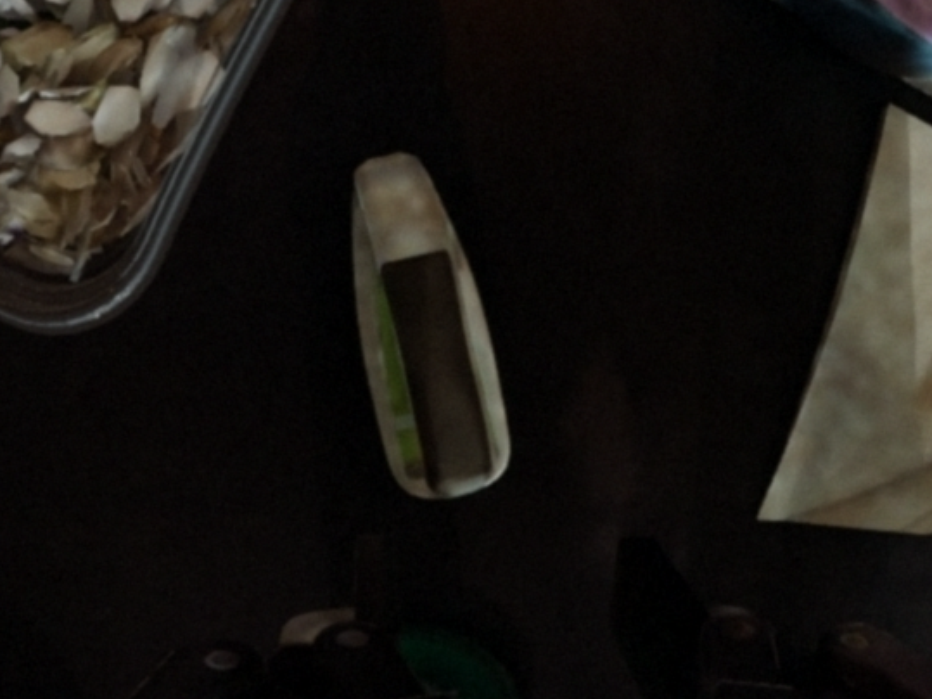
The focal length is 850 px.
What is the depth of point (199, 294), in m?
0.271
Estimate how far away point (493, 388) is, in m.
0.254
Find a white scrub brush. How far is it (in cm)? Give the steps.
Location: (441, 442)
Edge pixels: (384, 157), (459, 494)
Size in pixels = sqrt((459 - 384)**2 + (494 - 157)**2) = 345 px
Physical size ~ 9.5 cm
Distance = focal length * physical size / size in pixels = 850 * 9.5 / 345 = 23.4 cm
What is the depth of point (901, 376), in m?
0.277
